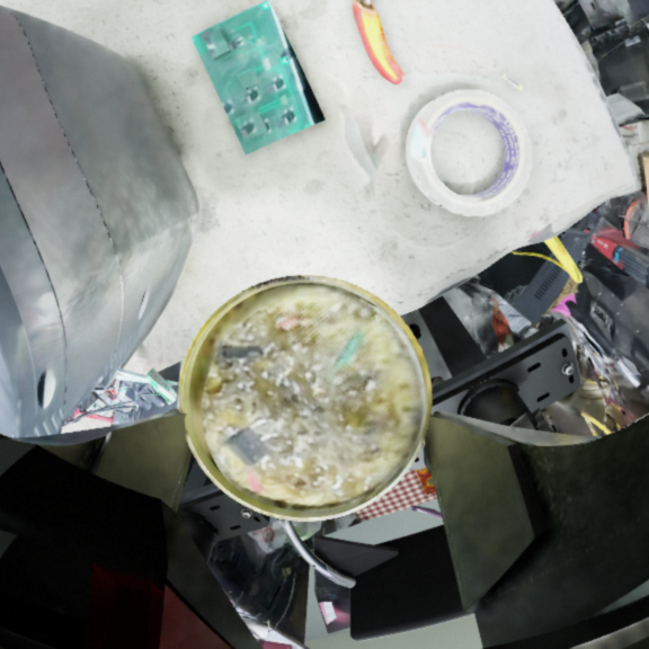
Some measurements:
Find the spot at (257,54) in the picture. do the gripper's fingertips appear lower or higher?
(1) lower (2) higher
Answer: 1
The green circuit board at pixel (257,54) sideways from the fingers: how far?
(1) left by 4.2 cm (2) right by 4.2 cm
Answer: 1
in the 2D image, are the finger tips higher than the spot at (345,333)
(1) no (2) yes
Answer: 1
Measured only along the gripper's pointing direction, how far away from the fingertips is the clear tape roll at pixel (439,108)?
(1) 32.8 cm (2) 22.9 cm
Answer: 2
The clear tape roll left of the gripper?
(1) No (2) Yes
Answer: 1
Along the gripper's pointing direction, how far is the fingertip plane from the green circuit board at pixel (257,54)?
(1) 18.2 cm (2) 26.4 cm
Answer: 2
